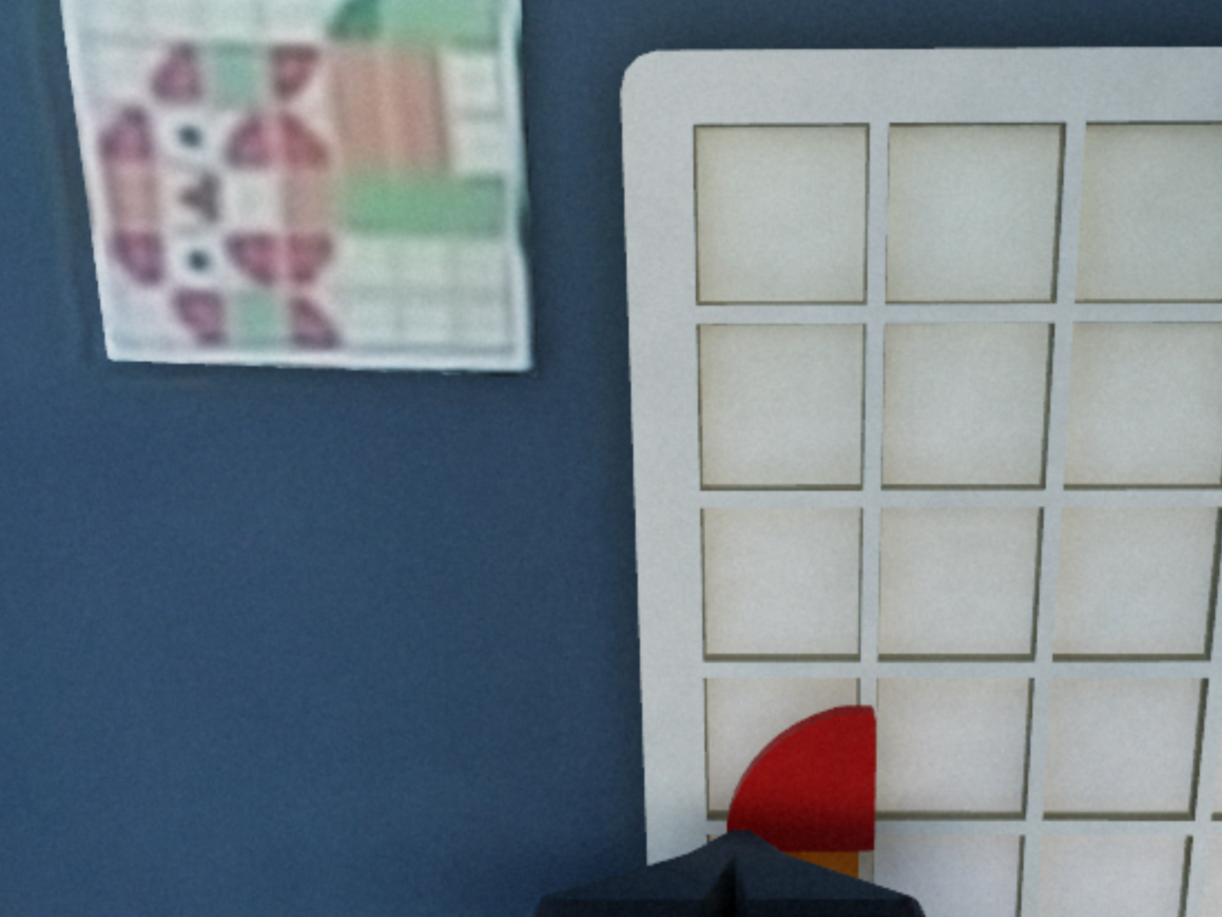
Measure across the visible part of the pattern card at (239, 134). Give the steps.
Physical size ≈ 6.8 cm
Edge pixels: (80, 142), (527, 122)
Size in the image = sqrt((527 - 80)^2 + (142 - 122)^2) = 447 px
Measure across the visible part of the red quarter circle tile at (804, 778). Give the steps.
Physical size ≈ 2.3 cm
Edge pixels: (740, 778), (876, 778)
Size in the image = 876 - 740 = 136 px
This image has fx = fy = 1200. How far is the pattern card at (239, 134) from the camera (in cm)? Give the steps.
Depth = focal length * physical size / size in the image = 1200 * 6.8 / 447 = 18.3 cm
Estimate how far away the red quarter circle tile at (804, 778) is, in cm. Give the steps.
Depth = focal length * physical size / size in the image = 1200 * 2.3 / 136 = 20.3 cm
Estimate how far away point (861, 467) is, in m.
0.192
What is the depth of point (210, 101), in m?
0.179
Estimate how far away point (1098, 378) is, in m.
0.188
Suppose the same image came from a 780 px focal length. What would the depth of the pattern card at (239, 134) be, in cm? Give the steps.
Depth = focal length * physical size / size in the image = 780 * 6.8 / 447 = 11.9 cm
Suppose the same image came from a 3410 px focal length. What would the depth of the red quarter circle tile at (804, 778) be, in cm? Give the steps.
Depth = focal length * physical size / size in the image = 3410 * 2.3 / 136 = 57.7 cm
